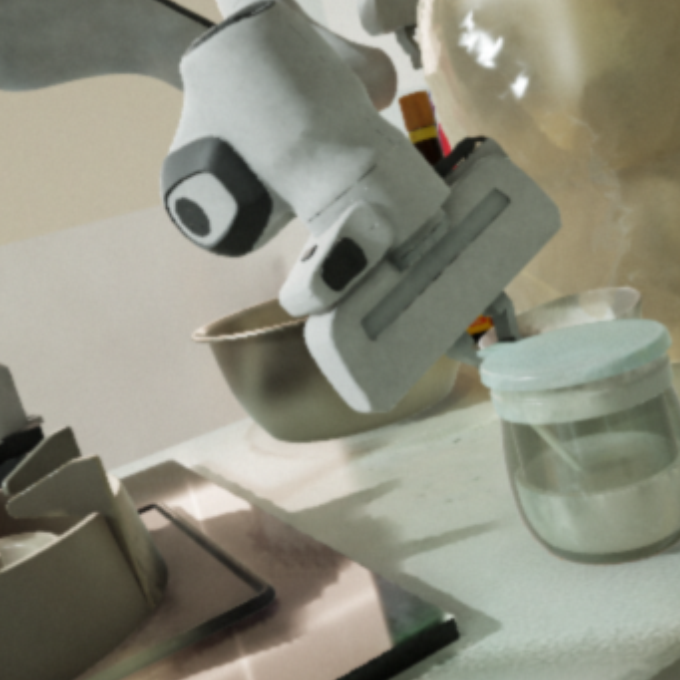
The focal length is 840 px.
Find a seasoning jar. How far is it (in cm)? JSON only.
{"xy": [593, 461], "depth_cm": 35.3}
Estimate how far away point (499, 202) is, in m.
0.568
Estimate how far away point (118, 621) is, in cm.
39.5
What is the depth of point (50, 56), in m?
0.627
